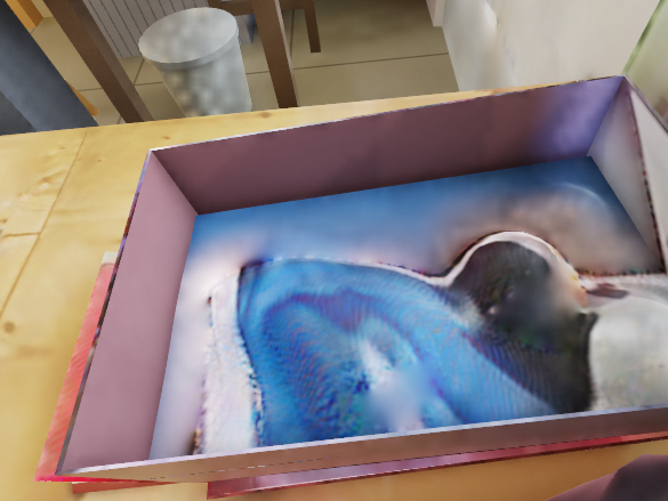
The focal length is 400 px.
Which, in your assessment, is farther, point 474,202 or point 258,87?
point 258,87

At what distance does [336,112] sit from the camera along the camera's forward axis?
559 millimetres

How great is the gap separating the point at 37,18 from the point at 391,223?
223.5cm

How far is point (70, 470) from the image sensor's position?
6.28 inches

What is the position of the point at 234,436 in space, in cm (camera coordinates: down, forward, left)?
(9.8, 21.1, 5.2)

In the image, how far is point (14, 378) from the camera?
1.299 ft

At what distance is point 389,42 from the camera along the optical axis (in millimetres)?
1438

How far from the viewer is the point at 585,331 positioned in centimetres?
20.9

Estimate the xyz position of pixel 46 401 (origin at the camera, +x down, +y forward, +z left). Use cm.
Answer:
(14.1, 38.0, 26.9)

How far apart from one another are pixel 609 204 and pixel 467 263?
4.41 inches

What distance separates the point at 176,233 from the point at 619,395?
10.72 inches

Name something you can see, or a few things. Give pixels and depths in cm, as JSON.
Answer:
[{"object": "dark red storage box", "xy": [500, 128], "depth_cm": 26.6}, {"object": "bucket", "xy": [182, 63], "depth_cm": 104.1}]

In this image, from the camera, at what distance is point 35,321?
1.405 ft

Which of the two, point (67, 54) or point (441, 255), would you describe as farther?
point (67, 54)

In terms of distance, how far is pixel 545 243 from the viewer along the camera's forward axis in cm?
23.2

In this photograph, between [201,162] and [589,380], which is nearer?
[589,380]

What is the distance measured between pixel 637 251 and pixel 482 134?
12.1cm

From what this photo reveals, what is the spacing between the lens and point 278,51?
26.59 inches
